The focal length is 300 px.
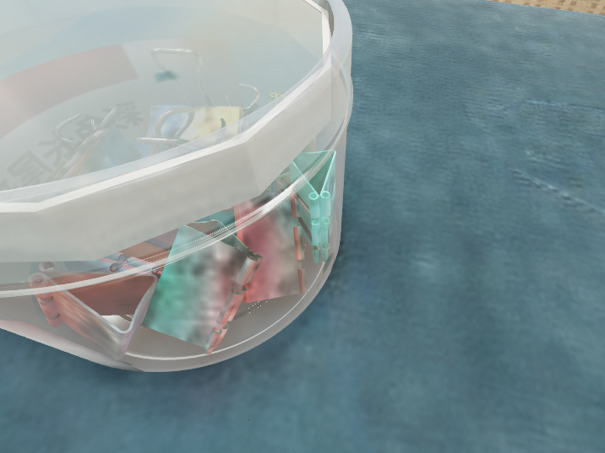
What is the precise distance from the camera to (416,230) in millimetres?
112

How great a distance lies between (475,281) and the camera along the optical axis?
9.6 centimetres

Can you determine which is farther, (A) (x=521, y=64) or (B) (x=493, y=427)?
(A) (x=521, y=64)

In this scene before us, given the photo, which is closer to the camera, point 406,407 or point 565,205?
point 406,407

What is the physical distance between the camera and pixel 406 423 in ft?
0.234

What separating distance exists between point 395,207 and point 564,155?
9.6cm

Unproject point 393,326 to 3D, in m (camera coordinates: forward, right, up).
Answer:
(0.089, 0.031, -0.033)

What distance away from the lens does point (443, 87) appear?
0.178m

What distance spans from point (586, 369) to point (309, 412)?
85 mm

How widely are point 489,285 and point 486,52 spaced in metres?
0.188

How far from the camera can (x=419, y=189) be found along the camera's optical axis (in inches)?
4.98

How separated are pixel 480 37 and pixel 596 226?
0.582 ft

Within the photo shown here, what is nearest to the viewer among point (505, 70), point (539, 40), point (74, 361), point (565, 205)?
point (74, 361)

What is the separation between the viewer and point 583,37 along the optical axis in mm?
214

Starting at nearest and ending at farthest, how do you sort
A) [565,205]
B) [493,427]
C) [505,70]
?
[493,427] → [565,205] → [505,70]

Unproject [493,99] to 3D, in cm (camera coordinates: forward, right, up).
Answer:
(16.7, 11.4, 7.2)

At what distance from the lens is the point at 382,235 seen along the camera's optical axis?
4.42 inches

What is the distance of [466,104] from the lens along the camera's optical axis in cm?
16.6

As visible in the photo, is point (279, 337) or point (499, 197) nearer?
point (279, 337)

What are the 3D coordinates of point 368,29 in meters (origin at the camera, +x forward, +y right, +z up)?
(0.232, 0.054, 0.142)

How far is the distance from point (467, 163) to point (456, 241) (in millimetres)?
49

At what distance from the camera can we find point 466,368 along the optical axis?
0.078 m

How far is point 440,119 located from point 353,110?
1.86 inches
